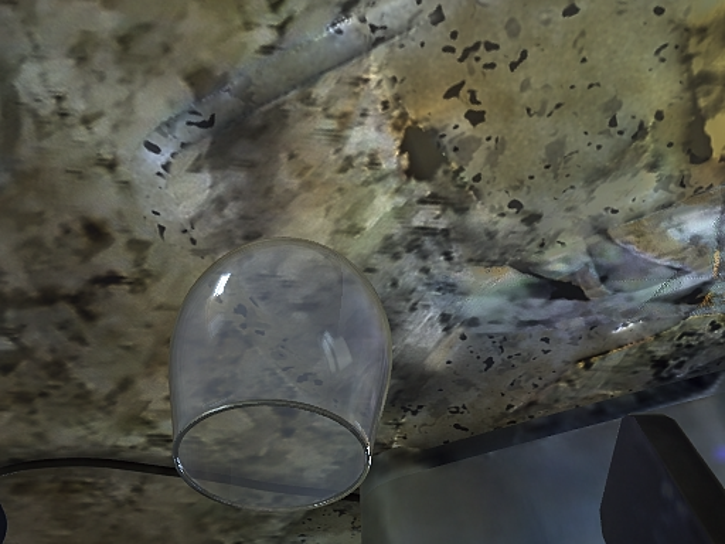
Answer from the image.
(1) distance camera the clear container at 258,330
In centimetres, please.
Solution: 20.2
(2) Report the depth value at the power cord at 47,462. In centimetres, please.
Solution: 35.6
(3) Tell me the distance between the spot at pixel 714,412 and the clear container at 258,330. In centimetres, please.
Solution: 22.5
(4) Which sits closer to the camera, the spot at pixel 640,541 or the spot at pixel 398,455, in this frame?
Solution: spot at pixel 640,541
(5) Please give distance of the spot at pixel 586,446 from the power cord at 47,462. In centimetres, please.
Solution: 29.6
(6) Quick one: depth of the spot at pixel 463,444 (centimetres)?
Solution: 33.7
